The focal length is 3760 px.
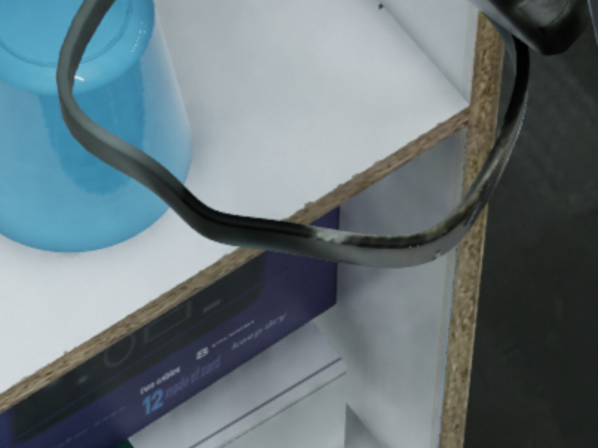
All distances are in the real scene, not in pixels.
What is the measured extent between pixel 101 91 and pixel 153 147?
1.74 inches

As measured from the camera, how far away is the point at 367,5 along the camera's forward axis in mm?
1233

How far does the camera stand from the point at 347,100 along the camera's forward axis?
1214 mm

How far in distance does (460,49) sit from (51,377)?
6.56 inches

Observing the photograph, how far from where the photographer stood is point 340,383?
1.433m

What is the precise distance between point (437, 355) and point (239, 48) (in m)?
0.194

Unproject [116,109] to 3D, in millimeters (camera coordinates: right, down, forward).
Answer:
(-55, -35, 1136)

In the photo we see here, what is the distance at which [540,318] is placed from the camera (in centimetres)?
242.6

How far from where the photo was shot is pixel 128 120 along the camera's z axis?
1.144 m

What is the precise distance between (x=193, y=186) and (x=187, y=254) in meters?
0.025

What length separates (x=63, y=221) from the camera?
117.2 centimetres

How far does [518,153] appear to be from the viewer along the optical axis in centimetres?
248.7

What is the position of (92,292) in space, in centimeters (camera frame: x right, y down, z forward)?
(-6.5, 2.2, 117.8)

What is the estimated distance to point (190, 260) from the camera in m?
1.184

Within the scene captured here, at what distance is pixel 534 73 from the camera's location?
99.16 inches

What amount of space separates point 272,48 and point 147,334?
0.168 metres

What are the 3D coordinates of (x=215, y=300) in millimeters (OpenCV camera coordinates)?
(-30, 28, 1368)

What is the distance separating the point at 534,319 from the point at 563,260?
48mm
